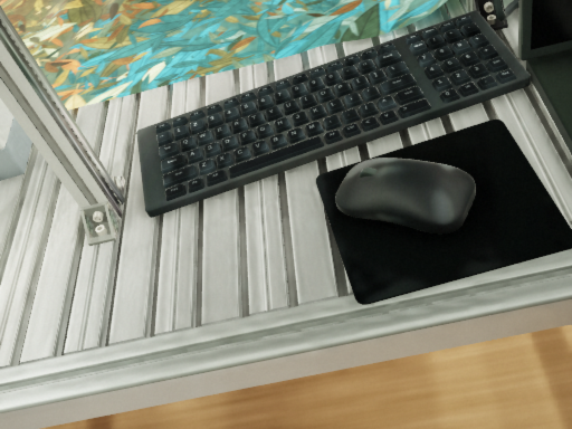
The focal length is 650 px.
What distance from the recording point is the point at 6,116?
0.70 meters

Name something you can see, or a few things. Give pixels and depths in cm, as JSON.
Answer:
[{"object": "black mouse", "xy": [430, 190], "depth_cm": 50.1}, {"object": "black keyboard", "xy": [306, 134], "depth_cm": 61.5}]

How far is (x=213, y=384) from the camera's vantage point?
1.669 ft

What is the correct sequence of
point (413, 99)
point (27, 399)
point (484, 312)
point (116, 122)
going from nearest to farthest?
point (484, 312)
point (27, 399)
point (413, 99)
point (116, 122)

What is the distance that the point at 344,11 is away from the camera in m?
0.76

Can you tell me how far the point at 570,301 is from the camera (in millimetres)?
458

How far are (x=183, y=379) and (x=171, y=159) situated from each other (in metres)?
0.23

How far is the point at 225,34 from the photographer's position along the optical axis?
31.40 inches

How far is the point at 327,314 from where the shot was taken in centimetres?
49.4

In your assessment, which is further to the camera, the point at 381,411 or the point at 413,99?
the point at 381,411

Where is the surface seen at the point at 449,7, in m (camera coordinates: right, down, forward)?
(0.180, -0.228, 0.715)

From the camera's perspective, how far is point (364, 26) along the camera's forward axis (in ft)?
2.40

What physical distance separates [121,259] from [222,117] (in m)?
0.18

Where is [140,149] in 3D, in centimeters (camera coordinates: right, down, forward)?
(-14.8, -6.7, 66.1)

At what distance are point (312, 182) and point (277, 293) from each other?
121 mm

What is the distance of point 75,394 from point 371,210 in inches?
10.81

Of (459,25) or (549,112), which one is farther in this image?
(459,25)

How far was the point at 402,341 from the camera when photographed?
0.48m
